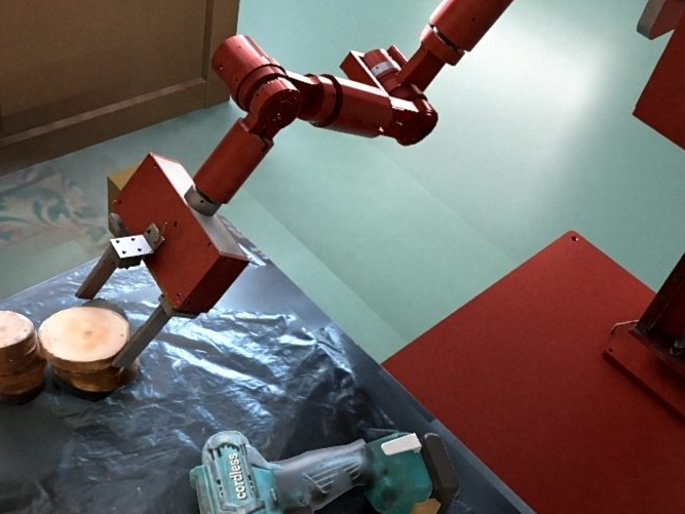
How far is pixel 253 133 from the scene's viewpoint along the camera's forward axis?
80.1cm

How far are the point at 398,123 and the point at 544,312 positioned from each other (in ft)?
1.522

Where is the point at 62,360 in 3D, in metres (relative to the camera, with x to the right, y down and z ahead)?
(-0.285, 0.105, 0.861)

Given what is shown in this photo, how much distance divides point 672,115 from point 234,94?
430mm

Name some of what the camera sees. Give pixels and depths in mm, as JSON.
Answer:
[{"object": "large wooden disc", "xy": [91, 334], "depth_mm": 887}, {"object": "small wooden disc", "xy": [18, 342], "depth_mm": 842}]

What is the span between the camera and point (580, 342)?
1.257 metres

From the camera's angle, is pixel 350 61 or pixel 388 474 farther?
pixel 350 61

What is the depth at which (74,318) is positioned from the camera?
898mm

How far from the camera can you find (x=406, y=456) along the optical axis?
822 mm

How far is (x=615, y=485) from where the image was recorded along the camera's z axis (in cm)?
108.7

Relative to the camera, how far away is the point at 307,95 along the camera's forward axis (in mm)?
864

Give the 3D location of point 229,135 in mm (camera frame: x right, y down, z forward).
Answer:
(-110, -119, 806)

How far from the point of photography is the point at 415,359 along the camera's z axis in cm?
117.8

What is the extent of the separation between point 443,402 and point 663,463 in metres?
0.327

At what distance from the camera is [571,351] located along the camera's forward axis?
48.84 inches

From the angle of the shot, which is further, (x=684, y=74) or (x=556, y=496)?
(x=556, y=496)

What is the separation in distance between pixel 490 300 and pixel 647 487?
0.363m

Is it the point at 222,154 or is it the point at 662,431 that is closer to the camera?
the point at 222,154
